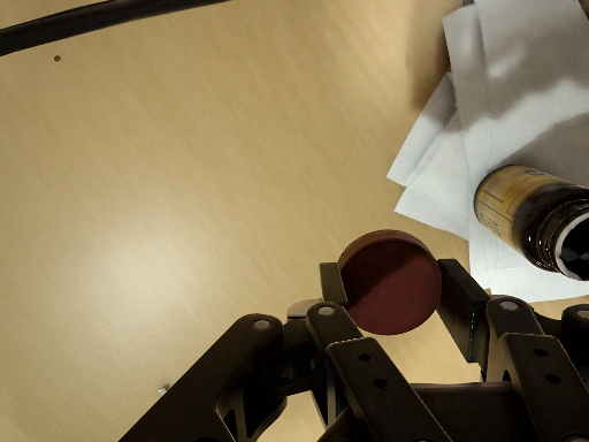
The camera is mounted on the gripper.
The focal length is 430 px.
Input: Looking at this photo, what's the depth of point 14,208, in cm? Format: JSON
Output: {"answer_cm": 29.7}
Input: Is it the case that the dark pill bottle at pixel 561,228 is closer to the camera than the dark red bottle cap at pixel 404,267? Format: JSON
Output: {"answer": false}
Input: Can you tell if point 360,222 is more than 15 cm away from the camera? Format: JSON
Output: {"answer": true}
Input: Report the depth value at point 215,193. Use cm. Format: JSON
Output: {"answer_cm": 29.3}
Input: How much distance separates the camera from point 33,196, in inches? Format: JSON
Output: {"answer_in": 11.6}
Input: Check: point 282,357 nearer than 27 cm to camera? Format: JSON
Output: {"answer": true}
